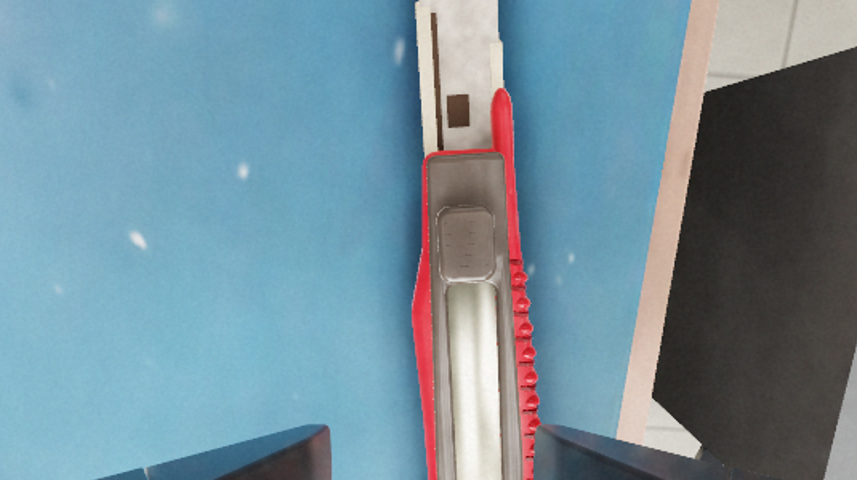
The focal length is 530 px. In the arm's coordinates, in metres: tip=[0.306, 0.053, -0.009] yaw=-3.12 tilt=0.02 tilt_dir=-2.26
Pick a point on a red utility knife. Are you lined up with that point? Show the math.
Red utility knife: at (478, 207)
Where the gripper would land: (428, 369)
Error right in the image ≈ 0.011 m
Error up in the image ≈ 0.038 m
Image right, in the arm's axes = (cos(yaw), sin(yaw)) = (cos(-3.12), sin(-3.12)) = (-1.000, -0.022)
Image up, in the arm's axes = (-sin(yaw), cos(yaw)) = (0.022, -1.000)
Move = error right · image right + error up · image up = 0.011 · (-1.000, -0.022) + 0.038 · (0.022, -1.000) = (-0.010, -0.038) m
Target = tip + move = (0.306, 0.053) + (-0.010, -0.038) = (0.296, 0.015) m
Length of the move = √((-0.010)² + (-0.038)²) = 0.039 m
Lined up (within 0.02 m)? 0.039 ≥ 0.02, so no
